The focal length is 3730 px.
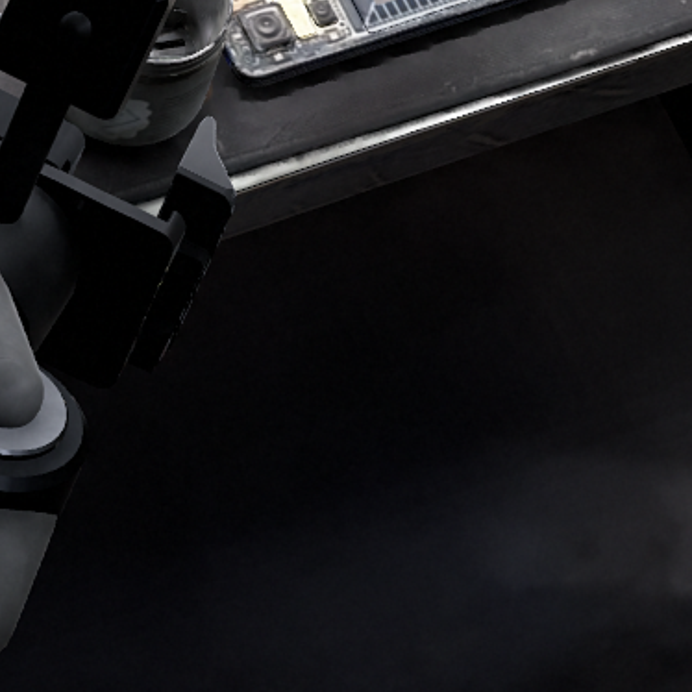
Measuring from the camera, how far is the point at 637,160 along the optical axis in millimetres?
2400

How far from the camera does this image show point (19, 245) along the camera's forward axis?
109.3 cm

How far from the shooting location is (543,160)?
2384 millimetres

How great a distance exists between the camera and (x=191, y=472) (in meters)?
2.238

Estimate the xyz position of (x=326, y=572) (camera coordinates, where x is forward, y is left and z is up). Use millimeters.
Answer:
(2229, 12, -135)

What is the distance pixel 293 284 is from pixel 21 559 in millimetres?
1293

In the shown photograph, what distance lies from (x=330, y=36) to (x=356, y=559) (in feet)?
3.230

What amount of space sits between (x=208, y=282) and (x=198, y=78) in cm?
107.6

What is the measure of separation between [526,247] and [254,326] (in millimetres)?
189

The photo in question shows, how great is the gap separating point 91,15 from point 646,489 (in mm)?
1273

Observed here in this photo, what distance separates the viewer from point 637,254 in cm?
236.9

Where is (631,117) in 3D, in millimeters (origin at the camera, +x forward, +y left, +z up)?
(2413, -185, 148)

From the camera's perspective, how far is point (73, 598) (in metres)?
2.187

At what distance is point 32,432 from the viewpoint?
3.383 ft

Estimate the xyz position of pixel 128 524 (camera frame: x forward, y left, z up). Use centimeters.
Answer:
(221.4, 12.9, -10.6)

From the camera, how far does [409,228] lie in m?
2.342

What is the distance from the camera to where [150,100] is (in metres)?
1.221
